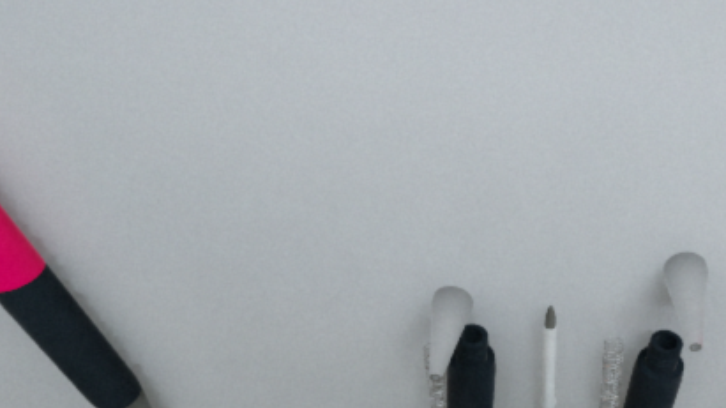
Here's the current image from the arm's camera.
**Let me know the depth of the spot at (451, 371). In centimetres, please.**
About 12.6 centimeters

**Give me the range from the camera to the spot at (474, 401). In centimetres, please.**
About 12.7 centimeters

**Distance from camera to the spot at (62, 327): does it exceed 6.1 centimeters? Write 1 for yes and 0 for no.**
1

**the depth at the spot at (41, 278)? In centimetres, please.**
About 14.1 centimeters

